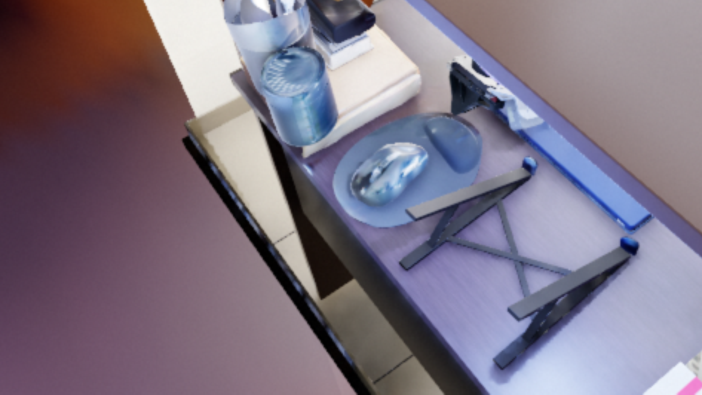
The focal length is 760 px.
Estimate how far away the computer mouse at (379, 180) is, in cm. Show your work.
Real size: about 11.5 cm
Edges: (360, 200), (415, 145)
Apparent size = sqrt((415 - 360)^2 + (200 - 145)^2) = 78 px
Distance from the camera = focal length * real size / apparent size = 760 * 11.5 / 78 = 112.1 cm
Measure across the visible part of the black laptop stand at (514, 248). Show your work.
Real size: about 21.0 cm
Edges: (458, 190), (572, 309)
Apparent size = sqrt((572 - 458)^2 + (309 - 190)^2) = 165 px
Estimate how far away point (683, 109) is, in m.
0.50
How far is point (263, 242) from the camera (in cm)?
193.2
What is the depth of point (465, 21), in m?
0.56
